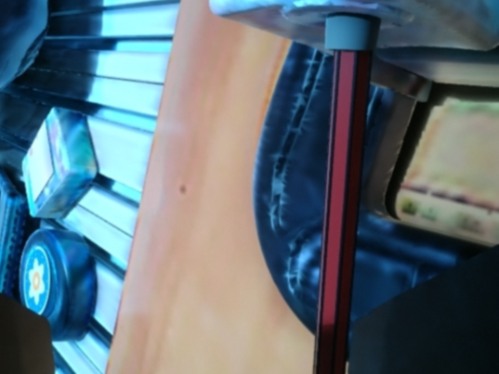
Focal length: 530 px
Relative to my fingers, pixel x=255, y=125 is on my right.
For the fingers to point right at pixel x=208, y=352, the wrist-cam view says move down.
The axial distance from the jaws to the small box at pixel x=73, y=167 is 0.250 m.
Aligning the TCP with the small box requires a shift to the left.
As shown by the wrist cam, the gripper reaches pixel x=114, y=358 in aim by moving down.
Taken left-right from the claw, pixel x=208, y=352 is located 0.003 m to the right.
In this image, the depth of pixel x=208, y=352 is roughly 0.241 m.
